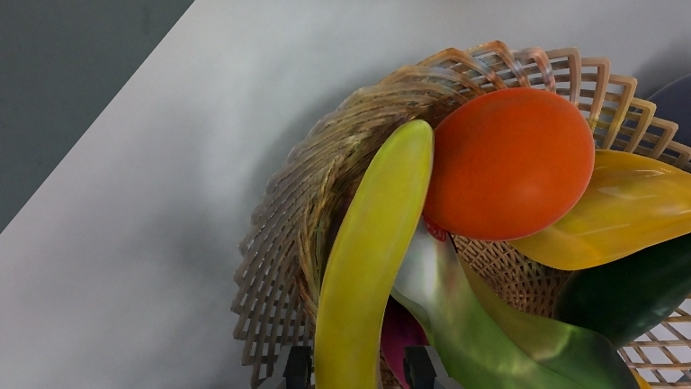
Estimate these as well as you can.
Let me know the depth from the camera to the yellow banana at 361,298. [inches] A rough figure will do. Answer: 4 in
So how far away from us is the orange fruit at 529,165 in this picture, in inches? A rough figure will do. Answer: 3 in
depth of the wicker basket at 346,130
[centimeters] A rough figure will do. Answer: 10 cm
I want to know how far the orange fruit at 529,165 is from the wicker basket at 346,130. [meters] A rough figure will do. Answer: 0.07 m
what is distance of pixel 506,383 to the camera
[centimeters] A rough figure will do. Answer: 11 cm
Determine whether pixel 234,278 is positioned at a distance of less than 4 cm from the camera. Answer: No
